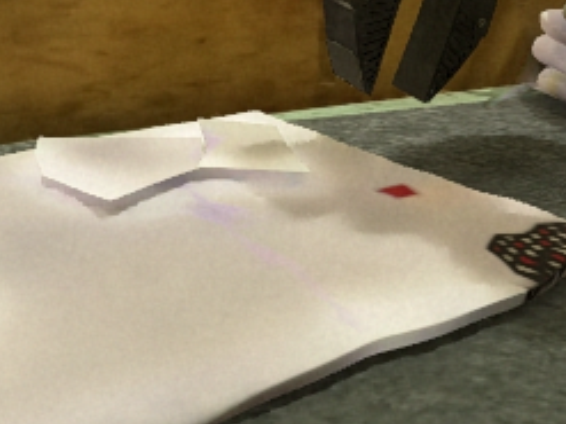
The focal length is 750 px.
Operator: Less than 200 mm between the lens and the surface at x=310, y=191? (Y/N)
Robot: N
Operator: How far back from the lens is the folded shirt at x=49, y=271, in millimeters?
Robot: 292
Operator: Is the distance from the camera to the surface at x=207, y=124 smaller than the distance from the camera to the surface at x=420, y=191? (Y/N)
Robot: N
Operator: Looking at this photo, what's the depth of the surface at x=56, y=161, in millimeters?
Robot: 386
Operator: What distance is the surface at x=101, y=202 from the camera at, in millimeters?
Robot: 346
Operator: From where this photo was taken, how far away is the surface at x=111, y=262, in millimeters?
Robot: 297
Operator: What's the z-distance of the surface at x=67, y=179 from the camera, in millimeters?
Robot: 361
